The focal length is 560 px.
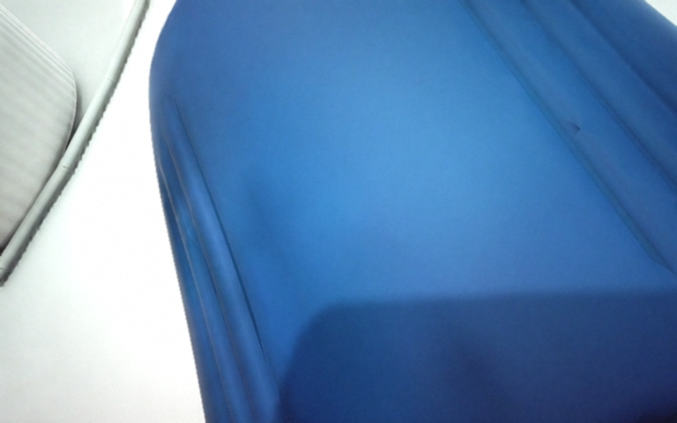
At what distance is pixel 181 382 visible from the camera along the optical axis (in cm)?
19.3

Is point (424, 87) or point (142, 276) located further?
point (142, 276)

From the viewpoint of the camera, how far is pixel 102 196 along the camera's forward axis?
270mm

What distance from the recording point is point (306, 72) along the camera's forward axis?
0.070 meters

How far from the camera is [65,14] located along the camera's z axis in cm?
40.1

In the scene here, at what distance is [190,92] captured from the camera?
3.19 inches

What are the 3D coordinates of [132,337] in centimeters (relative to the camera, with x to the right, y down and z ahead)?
(-7.9, 4.9, 21.5)

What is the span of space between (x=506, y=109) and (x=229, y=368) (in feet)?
0.153

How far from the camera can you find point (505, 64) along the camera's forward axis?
63mm

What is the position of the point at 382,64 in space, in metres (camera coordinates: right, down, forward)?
(0.005, -0.018, 0.067)

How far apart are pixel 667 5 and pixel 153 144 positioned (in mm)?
157

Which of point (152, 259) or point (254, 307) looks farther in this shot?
point (152, 259)

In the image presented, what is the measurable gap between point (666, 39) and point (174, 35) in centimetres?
6.8

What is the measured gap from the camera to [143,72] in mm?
306

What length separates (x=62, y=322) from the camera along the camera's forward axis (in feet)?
0.788

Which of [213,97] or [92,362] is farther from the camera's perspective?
[92,362]

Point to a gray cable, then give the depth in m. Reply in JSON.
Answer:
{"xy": [76, 145], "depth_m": 0.294}

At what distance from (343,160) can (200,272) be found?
29 mm
